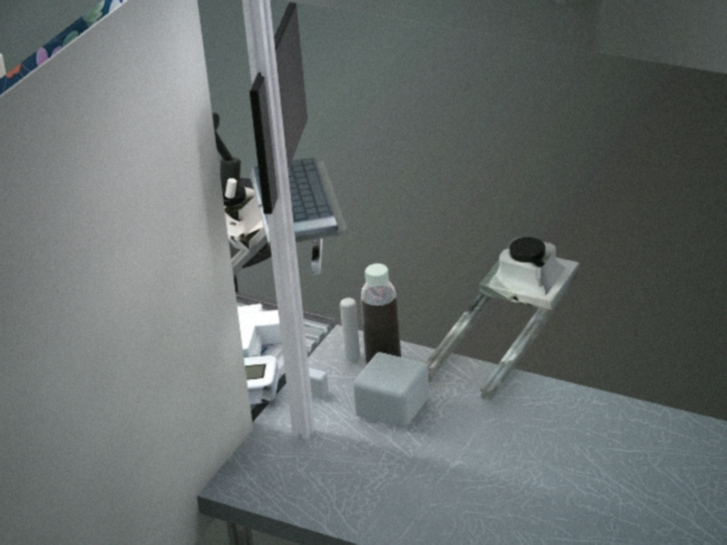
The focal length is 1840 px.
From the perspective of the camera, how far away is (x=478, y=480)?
117.85 inches

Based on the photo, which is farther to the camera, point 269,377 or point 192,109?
point 269,377

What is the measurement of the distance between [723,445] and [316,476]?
0.670m

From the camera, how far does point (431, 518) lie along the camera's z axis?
2.926m

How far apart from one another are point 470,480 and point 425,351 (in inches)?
14.38

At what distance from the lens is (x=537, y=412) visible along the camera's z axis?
312.9cm

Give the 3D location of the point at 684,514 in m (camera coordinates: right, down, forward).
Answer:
(0.504, 0.381, 2.893)

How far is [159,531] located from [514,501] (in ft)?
1.860

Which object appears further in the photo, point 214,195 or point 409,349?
point 409,349

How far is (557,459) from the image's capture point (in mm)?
3025

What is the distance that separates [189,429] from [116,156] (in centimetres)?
55.0

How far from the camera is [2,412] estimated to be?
97.23 inches

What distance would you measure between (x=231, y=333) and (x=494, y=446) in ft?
1.568

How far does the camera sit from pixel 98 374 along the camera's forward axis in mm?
2664

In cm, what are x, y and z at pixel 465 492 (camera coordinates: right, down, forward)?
(16.4, 35.5, 297.3)

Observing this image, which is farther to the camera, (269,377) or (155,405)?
(269,377)

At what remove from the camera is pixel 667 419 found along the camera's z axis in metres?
3.090

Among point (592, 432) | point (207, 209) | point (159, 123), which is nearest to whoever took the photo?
point (159, 123)

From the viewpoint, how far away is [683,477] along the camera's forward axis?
2.966 metres

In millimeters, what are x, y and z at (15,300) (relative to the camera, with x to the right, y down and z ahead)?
(-462, 37, 2441)

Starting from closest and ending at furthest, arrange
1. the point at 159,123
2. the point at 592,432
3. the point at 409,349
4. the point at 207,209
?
the point at 159,123 < the point at 207,209 < the point at 592,432 < the point at 409,349

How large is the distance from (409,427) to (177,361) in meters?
0.464

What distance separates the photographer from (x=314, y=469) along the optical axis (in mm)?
3045
